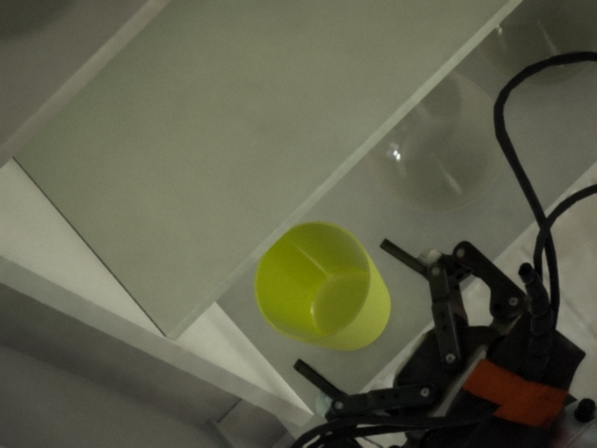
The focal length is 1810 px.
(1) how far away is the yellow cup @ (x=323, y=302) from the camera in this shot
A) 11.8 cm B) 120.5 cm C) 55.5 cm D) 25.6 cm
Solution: B)
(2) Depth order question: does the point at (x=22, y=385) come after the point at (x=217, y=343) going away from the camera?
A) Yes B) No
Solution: A)
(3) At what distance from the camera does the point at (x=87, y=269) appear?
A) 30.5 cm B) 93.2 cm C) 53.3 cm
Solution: B)
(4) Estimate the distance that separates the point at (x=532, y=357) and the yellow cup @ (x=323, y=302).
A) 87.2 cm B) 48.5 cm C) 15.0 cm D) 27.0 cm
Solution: D)
